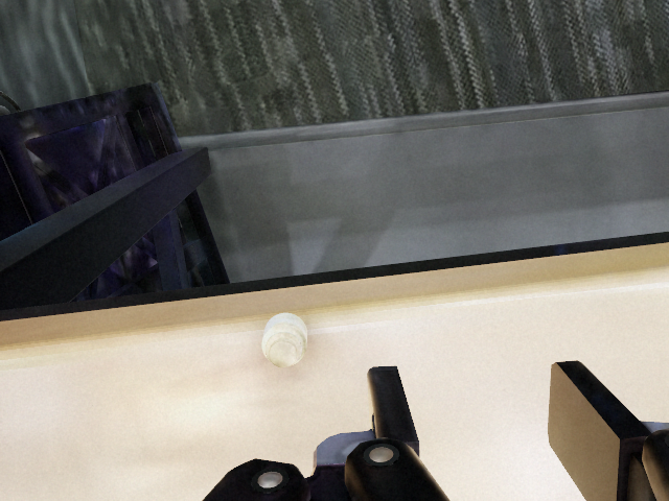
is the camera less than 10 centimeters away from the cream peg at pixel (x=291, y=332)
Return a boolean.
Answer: False
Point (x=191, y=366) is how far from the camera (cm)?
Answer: I'd estimate 23.0 centimeters.
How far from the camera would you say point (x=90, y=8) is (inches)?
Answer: Point (x=90, y=8) sits about 44.8 inches away.
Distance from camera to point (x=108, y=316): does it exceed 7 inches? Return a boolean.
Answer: True
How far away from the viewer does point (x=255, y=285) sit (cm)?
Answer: Somewhere near 33.5 centimeters.
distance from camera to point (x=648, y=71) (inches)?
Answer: Estimated at 45.9 inches.
